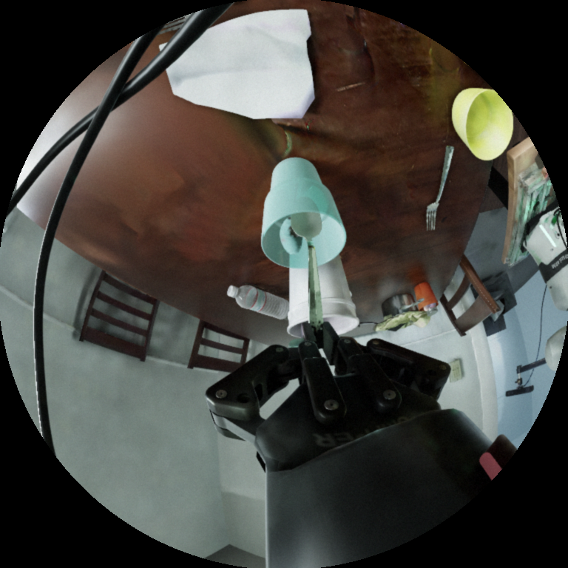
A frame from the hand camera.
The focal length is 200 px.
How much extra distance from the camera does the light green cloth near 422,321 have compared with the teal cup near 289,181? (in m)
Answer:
Something like 0.404 m.
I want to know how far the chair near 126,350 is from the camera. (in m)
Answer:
Roughly 0.794 m from the viewpoint.
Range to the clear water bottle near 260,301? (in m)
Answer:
I'd estimate 0.520 m.
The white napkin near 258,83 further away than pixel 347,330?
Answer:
no
